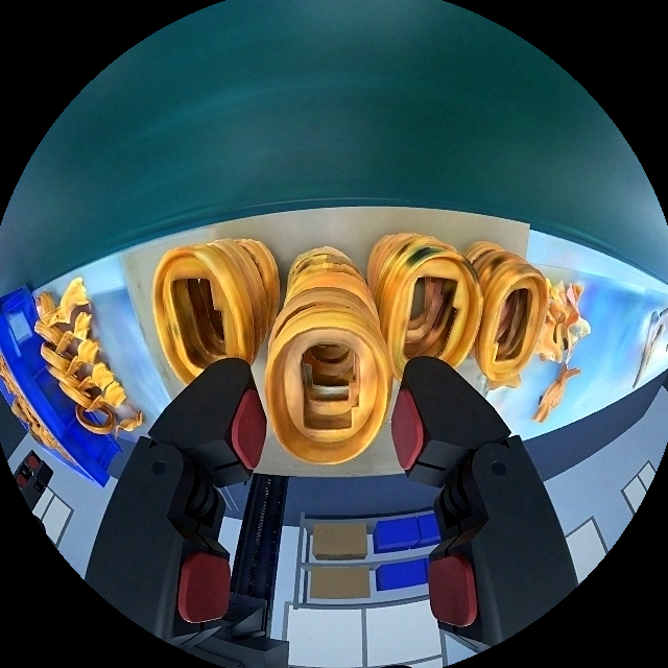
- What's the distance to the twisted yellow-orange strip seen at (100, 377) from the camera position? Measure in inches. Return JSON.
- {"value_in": 9.6}
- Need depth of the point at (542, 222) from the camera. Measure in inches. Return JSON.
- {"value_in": 6.4}
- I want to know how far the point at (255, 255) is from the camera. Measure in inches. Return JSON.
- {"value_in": 5.8}
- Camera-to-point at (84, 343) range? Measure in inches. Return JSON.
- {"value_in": 8.0}
